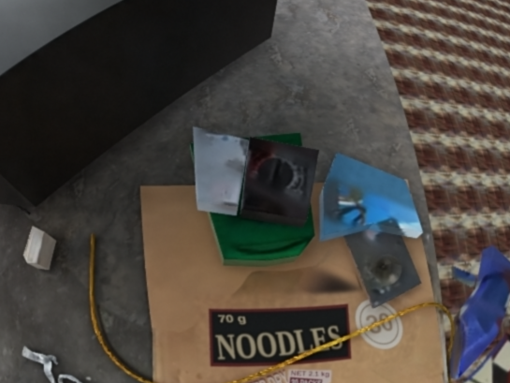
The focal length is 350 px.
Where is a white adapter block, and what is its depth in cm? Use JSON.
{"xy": [37, 250], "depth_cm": 39.2}
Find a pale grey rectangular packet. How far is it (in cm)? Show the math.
Position in the image: (221, 165)
Opposite edges: (208, 211), (221, 133)
Size in pixels = √((221 − 208)² + (211 − 133)²) = 79 px
Real size ≈ 10.5 cm
Depth = focal length × real size ÷ size in pixels = 350 × 10.5 ÷ 79 = 46.5 cm
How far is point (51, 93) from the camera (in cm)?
32.5
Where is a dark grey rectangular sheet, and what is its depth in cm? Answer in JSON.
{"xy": [376, 272], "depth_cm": 42.4}
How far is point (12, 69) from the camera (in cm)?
26.8
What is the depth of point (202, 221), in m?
0.468
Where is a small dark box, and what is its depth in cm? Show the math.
Position in the image: (269, 174)
Opposite edges: (271, 222), (284, 143)
Size in pixels = √((284 − 271)² + (222 − 143)²) = 80 px
Real size ≈ 10.6 cm
Depth = focal length × real size ÷ size in pixels = 350 × 10.6 ÷ 80 = 46.4 cm
